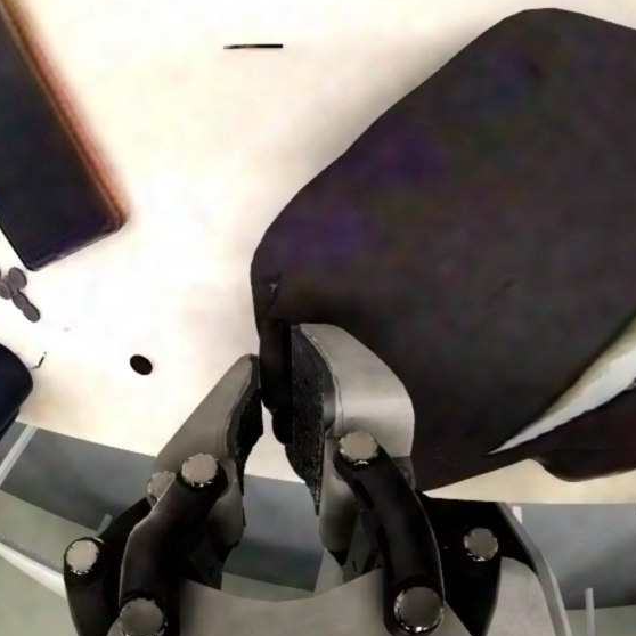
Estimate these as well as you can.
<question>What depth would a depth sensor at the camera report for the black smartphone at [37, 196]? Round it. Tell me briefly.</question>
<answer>It's 15 cm away.</answer>
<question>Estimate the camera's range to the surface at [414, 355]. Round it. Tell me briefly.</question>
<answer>Looks like 14 cm.</answer>
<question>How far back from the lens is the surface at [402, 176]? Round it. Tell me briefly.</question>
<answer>That's 10 cm.</answer>
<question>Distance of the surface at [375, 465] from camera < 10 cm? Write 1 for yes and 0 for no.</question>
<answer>1</answer>
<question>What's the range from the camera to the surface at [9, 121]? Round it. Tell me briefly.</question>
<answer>Maybe 13 cm.</answer>
